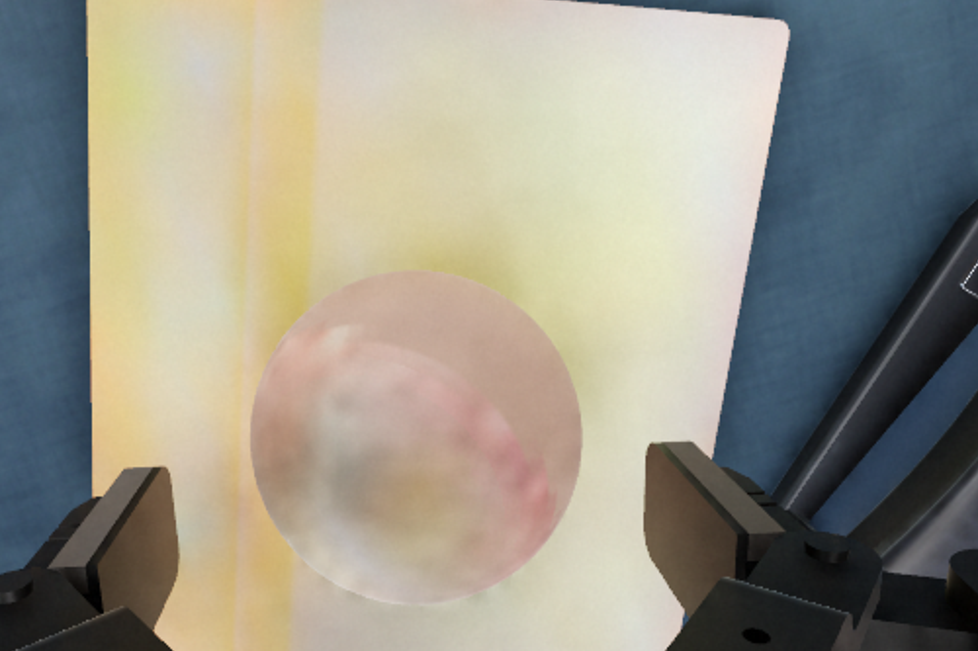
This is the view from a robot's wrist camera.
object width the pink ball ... 6 cm
